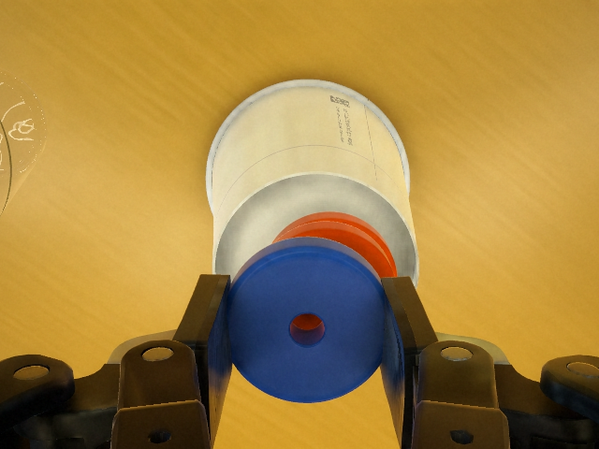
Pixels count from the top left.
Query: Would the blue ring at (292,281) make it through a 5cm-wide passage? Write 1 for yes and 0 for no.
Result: 1
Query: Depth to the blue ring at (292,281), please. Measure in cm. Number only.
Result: 14.6
